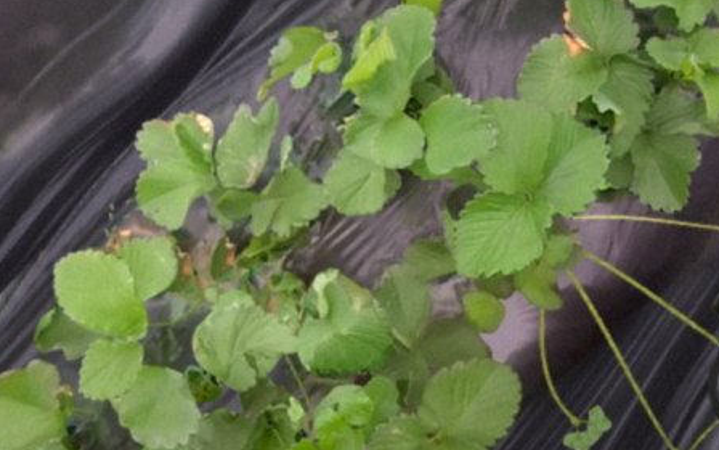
> distance from camera to pixel (x=540, y=304)?
roughly 80.2 centimeters
> How far is pixel (x=552, y=188) from where the picture was taken?
roughly 78.1 centimeters
> Less than 170 centimeters from the camera: is that where pixel (x=483, y=410) is?
yep
> Could you estimate how far pixel (x=422, y=251) is from the camera?
roughly 83.5 centimeters
> Is pixel (x=498, y=291) out past 200 centimeters from the camera?
nope
